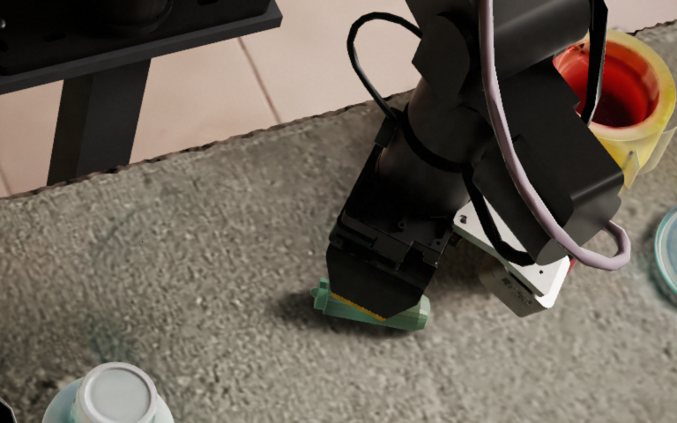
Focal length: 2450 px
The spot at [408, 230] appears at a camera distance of 1.4 meters.
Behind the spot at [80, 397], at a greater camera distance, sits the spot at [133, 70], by 0.4 meters.
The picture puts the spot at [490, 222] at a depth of 1.3 meters.
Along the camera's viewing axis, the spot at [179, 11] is 1.6 meters out.
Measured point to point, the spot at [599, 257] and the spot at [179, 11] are 0.5 meters apart.
